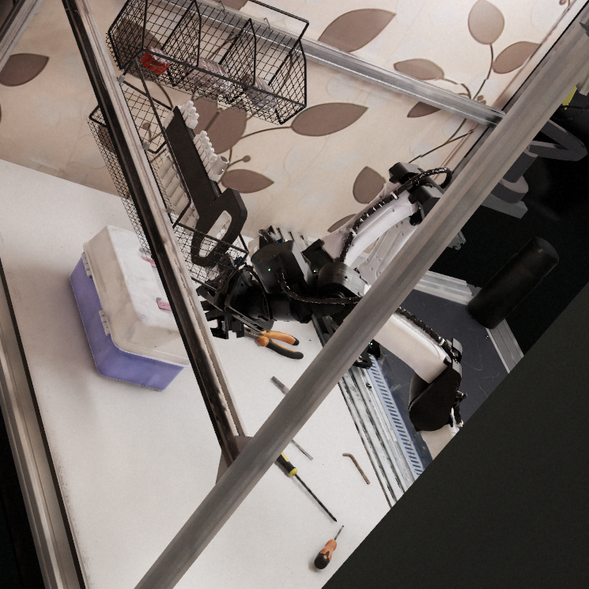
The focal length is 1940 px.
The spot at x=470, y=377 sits 3.9 meters from the camera.
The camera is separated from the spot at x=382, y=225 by 3.4 meters.
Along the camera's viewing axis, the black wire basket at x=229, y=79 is 3.4 meters out.
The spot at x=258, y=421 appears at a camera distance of 3.3 meters.
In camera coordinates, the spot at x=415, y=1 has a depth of 3.6 meters.
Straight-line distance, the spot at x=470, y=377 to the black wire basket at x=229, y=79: 0.9 meters.
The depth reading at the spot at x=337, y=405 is 3.5 meters.
